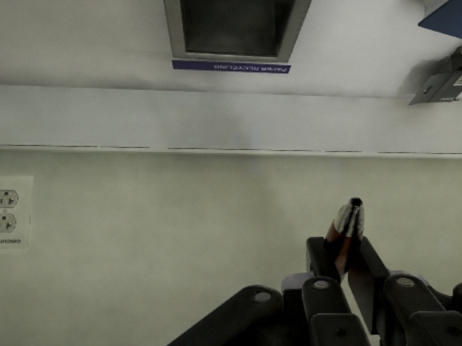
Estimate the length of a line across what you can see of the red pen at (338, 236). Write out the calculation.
True span ≈ 1.2 cm
Opposite edges: (327, 232), (359, 245)
Span in pixels = √((359 − 327)² + (245 − 232)²) = 35 px
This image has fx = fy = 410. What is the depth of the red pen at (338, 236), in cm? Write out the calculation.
Depth = focal length × true span / span in pixels = 410 × 1.2 / 35 = 14.1 cm
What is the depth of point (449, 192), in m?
0.738
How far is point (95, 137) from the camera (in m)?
0.652
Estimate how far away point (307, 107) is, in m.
0.706
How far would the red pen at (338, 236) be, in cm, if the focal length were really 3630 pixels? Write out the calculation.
Depth = focal length × true span / span in pixels = 3630 × 1.2 / 35 = 124.5 cm
